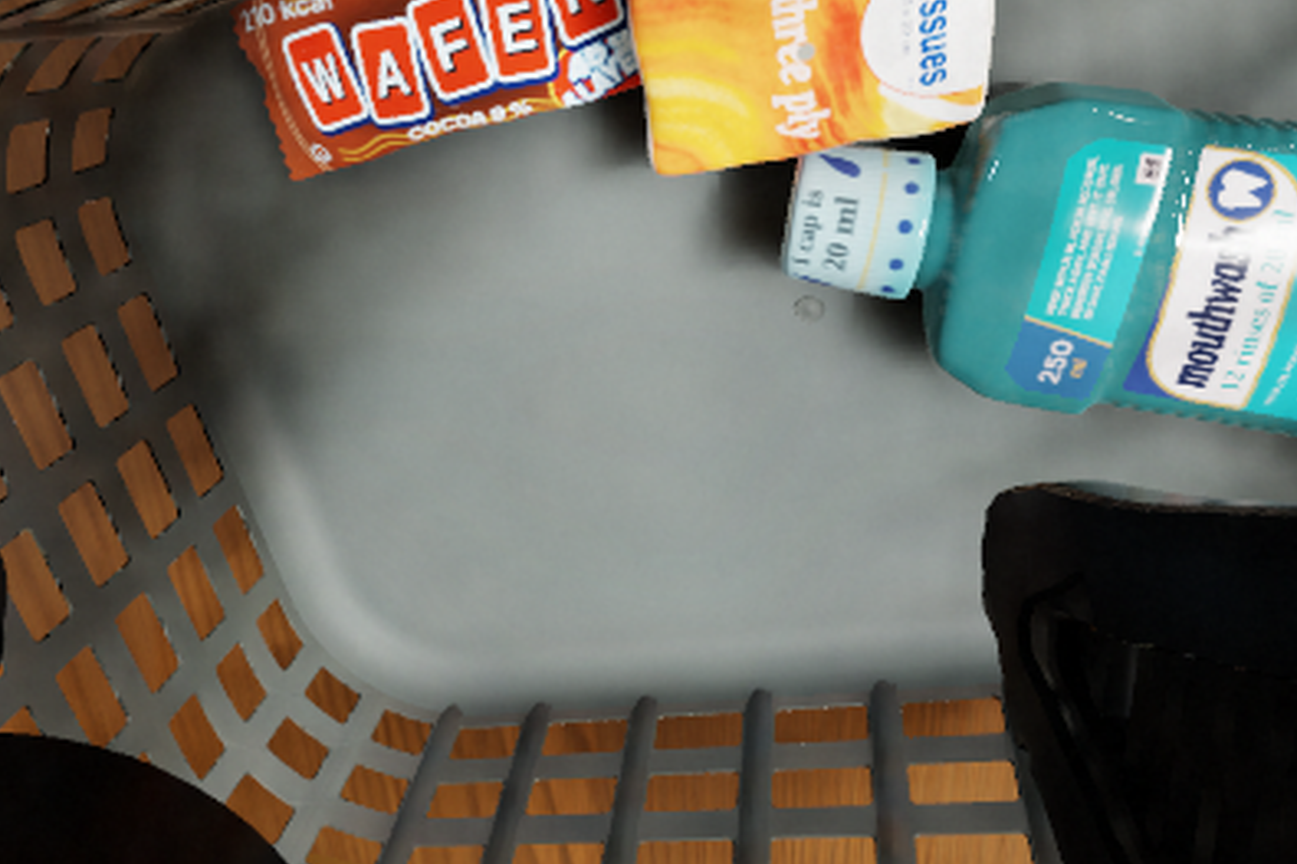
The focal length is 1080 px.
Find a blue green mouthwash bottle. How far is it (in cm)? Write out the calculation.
Location: (1187, 234)
Endpoints: (1146, 409), (1194, 109)
Span in the image = sqrt((1194 - 1146)**2 + (409 - 109)**2) = 304 px
Real span ~ 6.7 cm
Depth = focal length * real span / span in the image = 1080 * 6.7 / 304 = 23.8 cm
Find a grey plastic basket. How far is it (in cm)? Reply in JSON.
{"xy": [595, 477], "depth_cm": 32.6}
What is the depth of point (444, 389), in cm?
32.5
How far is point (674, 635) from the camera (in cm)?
34.3
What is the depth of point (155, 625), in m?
0.434
